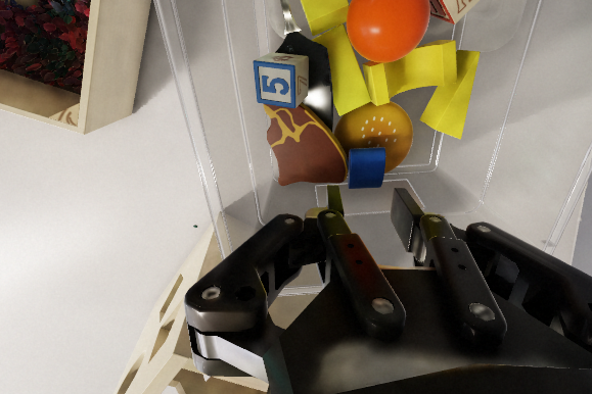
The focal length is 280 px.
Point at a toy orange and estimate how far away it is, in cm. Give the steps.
Pixel: (379, 12)
Endpoints: (346, 16), (429, 16)
Apparent span = 429 - 346 = 83 px
Physical span: about 5.0 cm
Distance = focal length * physical span / apparent span = 280 * 5.0 / 83 = 16.9 cm
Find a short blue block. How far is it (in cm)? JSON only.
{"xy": [366, 166], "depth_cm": 22.2}
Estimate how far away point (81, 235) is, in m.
0.26
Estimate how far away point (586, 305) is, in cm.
7.9
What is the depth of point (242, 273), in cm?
8.7
